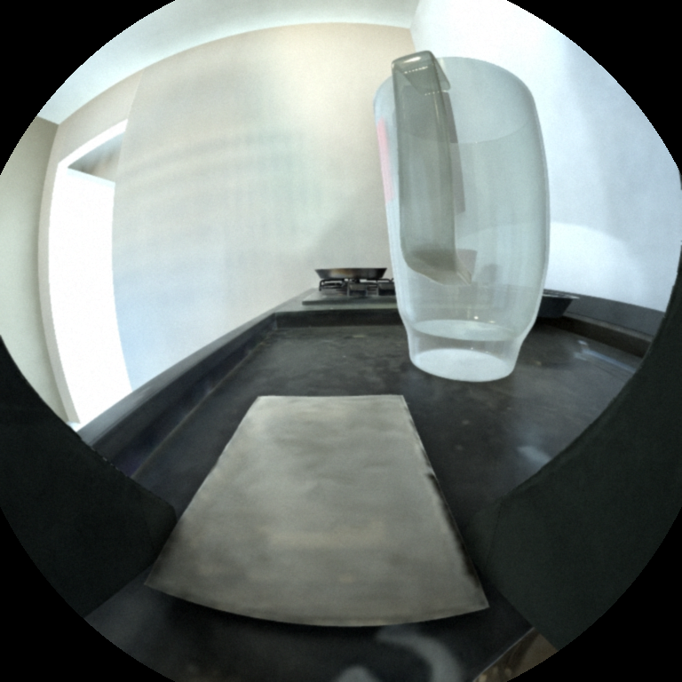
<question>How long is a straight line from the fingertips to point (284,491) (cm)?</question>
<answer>1.5 centimeters</answer>
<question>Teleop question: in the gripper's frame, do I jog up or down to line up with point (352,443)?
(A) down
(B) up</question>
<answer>B</answer>
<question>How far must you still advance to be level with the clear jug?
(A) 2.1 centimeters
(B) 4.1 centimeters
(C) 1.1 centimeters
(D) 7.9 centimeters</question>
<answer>B</answer>
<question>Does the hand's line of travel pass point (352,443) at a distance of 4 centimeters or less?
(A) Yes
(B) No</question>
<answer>A</answer>
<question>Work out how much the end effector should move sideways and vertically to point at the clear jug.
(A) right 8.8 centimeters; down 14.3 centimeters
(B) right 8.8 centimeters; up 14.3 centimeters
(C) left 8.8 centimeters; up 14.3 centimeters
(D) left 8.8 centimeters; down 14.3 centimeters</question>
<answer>B</answer>
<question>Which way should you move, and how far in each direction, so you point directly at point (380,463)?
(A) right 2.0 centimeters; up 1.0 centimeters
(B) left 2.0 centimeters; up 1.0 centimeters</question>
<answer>A</answer>
